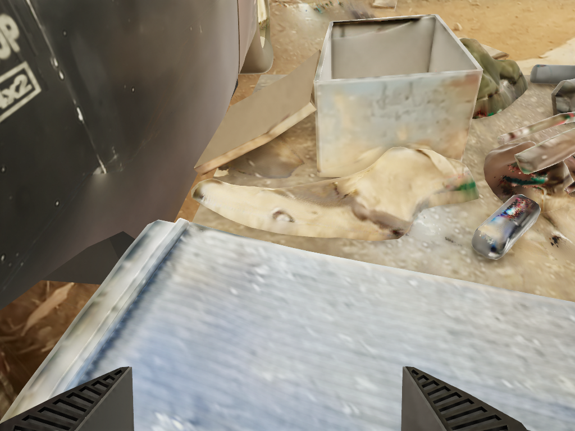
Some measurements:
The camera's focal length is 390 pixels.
The vector from the crumpled beige cloth at pixel 357,200 to the brown wooden board at pixel 285,95 has a length of 235 millimeters.
In the comparison between the surface at 324,116 and the brown wooden board at pixel 285,95, the closer to the camera is the surface at 324,116.
The distance separating the surface at 339,187 and the surface at 437,371 is roughly 281 millimeters.
The picture puts the surface at 371,206 at a depth of 499 millimeters.
Of the surface at 437,170 and the surface at 437,371, the camera is farther from the surface at 437,170.
From the camera's viewpoint, the farther of the surface at 402,363 and the crumpled beige cloth at pixel 357,200 is the crumpled beige cloth at pixel 357,200.
As for the surface at 114,392 and the surface at 339,187, the farther away is the surface at 339,187.
